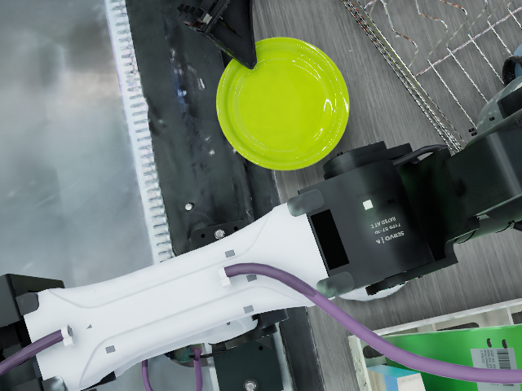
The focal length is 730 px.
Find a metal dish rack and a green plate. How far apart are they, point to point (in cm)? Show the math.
Metal dish rack: at (404, 72), depth ≈ 80.6 cm
Green plate: at (273, 129), depth ≈ 83.4 cm
Gap in the image plane ≈ 15.6 cm
Depth gap = 83.4 − 80.6 = 2.8 cm
Distance = √(gap in the image plane² + depth gap²) = √(15.6² + 2.8²) = 15.8 cm
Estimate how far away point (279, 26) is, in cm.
92.7
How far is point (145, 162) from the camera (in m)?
0.899
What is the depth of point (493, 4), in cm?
92.7
